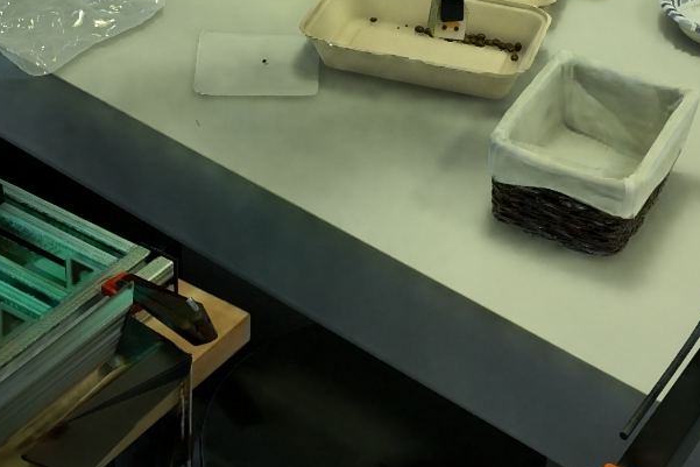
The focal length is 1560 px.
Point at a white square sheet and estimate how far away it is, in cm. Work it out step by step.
Location: (294, 64)
Endpoints: (195, 62), (318, 65)
Span in the image = sqrt((318 - 195)^2 + (65 - 62)^2) = 123 px
Physical span: about 12.6 cm
Depth = focal length * physical span / span in the image = 1560 * 12.6 / 123 = 159.8 cm
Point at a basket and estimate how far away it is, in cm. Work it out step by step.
Location: (561, 155)
Endpoints: (500, 119), (667, 181)
Span in the image = sqrt((667 - 500)^2 + (181 - 119)^2) = 178 px
Physical span: about 15.9 cm
Depth = focal length * physical span / span in the image = 1560 * 15.9 / 178 = 139.3 cm
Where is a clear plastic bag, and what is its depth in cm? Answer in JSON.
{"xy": [89, 1], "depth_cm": 164.5}
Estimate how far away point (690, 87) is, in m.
1.432
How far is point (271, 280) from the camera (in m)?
1.466
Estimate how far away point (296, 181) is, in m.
1.431
